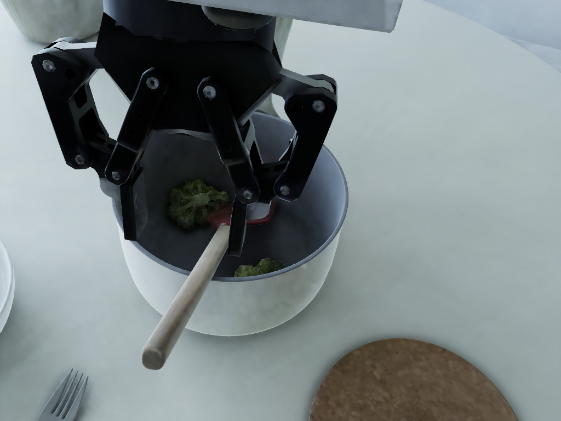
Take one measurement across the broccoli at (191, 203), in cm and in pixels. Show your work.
Actual size ≈ 5.2 cm
Opposite edges: (175, 220), (209, 186)
Size in pixels = √((209 − 175)² + (220 − 186)²) = 48 px
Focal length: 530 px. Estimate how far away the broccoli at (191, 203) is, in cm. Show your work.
Depth = focal length × actual size ÷ size in pixels = 530 × 5.2 ÷ 48 = 57.4 cm
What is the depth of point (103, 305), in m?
0.50
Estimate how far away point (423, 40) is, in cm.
86.2
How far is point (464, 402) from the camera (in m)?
0.46
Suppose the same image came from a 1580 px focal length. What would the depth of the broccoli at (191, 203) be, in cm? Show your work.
Depth = focal length × actual size ÷ size in pixels = 1580 × 5.2 ÷ 48 = 171.2 cm
